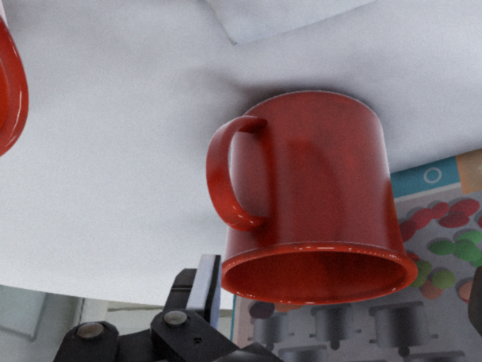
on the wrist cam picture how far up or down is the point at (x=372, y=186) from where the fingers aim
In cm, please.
Up: 2.1 cm.
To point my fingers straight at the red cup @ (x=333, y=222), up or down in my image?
Up.
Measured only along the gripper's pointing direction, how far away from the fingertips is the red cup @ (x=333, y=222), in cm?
Approx. 1.4 cm.
